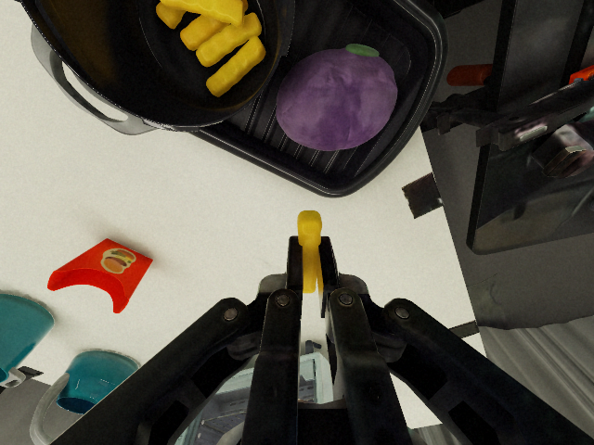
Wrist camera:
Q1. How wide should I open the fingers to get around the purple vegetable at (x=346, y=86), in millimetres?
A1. Roughly 83 mm.

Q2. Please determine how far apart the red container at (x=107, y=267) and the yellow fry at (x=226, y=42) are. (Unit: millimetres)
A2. Roughly 267 mm.

